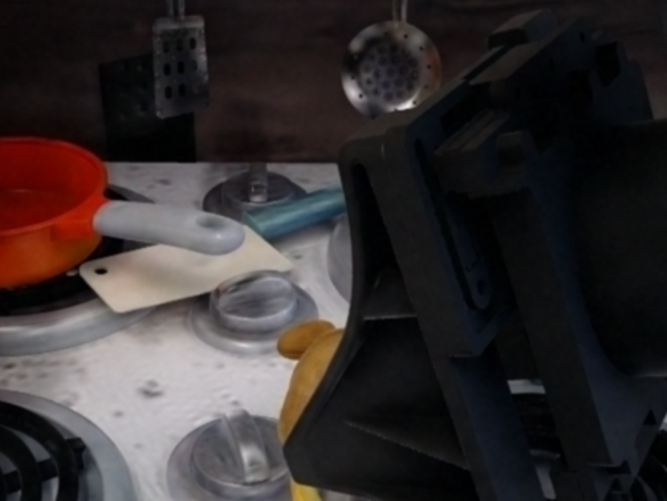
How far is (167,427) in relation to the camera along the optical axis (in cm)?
39.0

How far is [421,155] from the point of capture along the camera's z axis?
8.21 inches

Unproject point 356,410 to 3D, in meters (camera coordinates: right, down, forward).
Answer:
(0.006, 0.040, 0.268)

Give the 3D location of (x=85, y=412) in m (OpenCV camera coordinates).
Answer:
(-0.092, 0.060, 0.396)

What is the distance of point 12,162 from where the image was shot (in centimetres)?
48.9

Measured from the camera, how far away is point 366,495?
0.907 feet

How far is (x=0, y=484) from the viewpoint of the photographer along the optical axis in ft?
1.10

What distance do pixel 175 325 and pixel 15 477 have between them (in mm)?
113

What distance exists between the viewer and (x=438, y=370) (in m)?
0.22

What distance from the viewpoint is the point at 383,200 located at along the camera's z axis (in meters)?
0.21

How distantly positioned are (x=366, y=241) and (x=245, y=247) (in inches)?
9.94

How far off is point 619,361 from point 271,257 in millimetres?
255

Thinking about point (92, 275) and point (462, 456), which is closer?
point (462, 456)

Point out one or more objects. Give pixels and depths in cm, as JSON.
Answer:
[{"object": "perforated kitchen utensil", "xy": [174, 106], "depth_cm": 49.1}, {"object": "orange pot", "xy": [49, 183], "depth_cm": 49.2}, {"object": "skimmer", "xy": [369, 98], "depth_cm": 49.0}, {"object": "stove knob", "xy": [243, 297], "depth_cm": 43.8}]

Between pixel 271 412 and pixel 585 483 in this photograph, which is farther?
pixel 271 412

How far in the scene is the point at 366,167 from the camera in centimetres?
20.8

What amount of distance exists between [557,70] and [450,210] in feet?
0.15

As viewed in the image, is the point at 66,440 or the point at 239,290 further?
the point at 239,290
